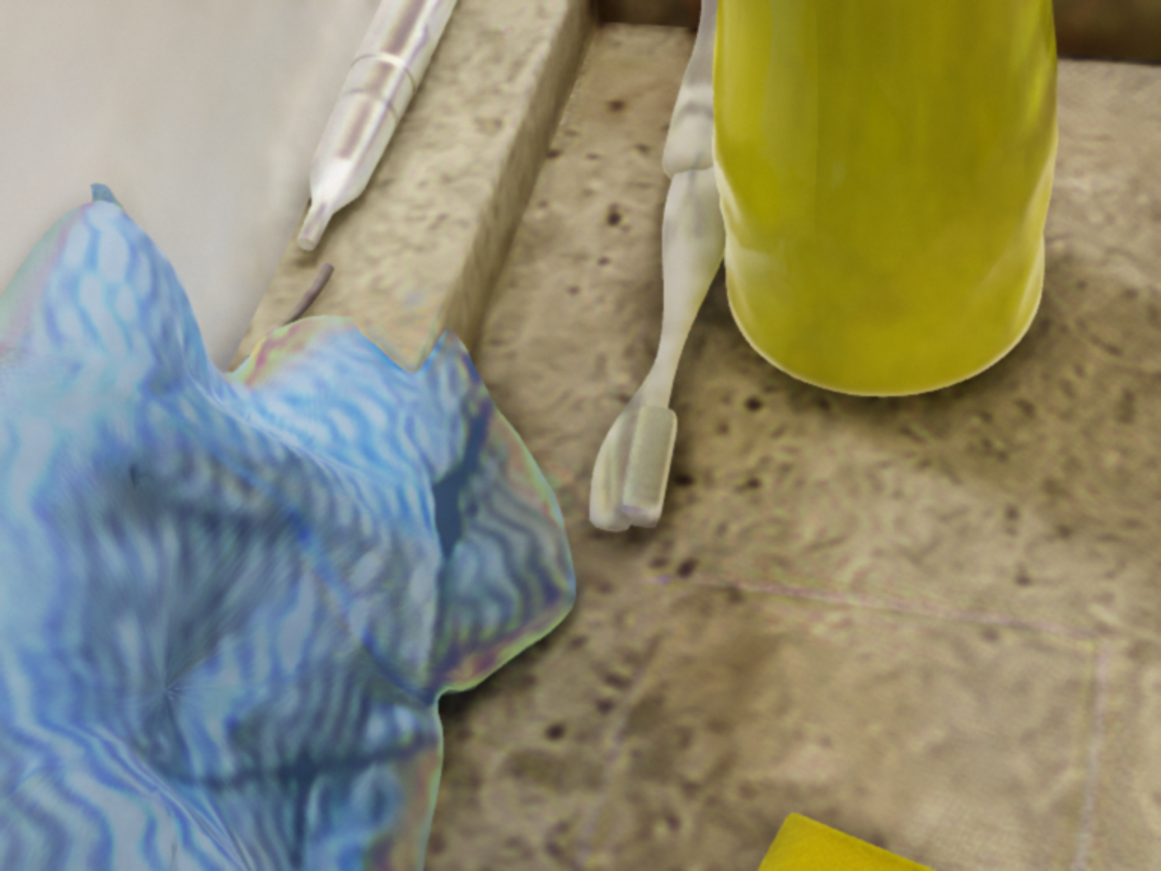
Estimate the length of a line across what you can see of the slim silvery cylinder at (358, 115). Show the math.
Actual size ≈ 1.4 cm
Endpoints: (335, 105), (394, 131)
Size in pixels = √((394 − 335)² + (131 − 105)²) = 64 px
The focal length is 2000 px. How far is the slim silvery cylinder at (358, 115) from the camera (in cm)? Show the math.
Depth = focal length × actual size ÷ size in pixels = 2000 × 1.4 ÷ 64 = 43.8 cm
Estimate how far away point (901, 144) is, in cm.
34.6
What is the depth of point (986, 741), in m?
0.35
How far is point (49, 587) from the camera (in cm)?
30.3
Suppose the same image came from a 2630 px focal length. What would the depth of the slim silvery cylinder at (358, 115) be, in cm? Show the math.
Depth = focal length × actual size ÷ size in pixels = 2630 × 1.4 ÷ 64 = 57.5 cm
